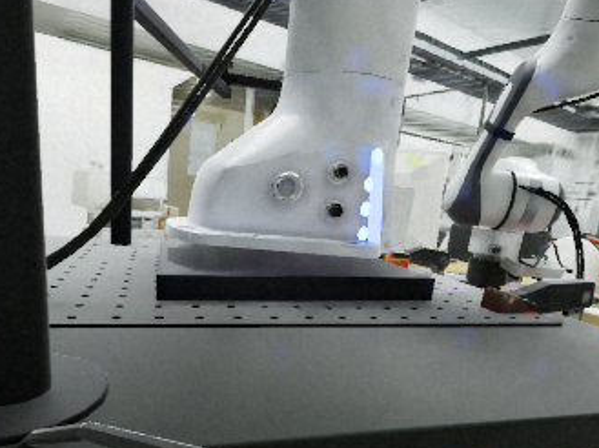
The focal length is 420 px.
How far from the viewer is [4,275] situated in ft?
0.415

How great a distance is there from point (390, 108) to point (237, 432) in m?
0.309

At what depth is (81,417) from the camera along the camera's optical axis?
0.421 feet

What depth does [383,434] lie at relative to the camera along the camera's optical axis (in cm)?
14.5

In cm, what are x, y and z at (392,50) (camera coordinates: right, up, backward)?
(7.0, 12.7, -37.2)

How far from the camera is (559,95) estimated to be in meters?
0.655

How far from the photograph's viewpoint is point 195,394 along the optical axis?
15.7 centimetres

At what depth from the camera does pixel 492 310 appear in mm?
354

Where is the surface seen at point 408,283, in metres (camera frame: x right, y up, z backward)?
(0.088, -0.058, -0.351)

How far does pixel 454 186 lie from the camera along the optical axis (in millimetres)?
750

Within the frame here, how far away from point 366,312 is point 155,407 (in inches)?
7.69

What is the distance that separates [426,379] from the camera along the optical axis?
20.0 centimetres

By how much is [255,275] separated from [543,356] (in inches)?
7.64

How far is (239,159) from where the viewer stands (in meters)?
0.341

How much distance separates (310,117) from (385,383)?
0.763 ft

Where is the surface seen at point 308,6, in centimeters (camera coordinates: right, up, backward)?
(0.3, 16.2, -37.4)
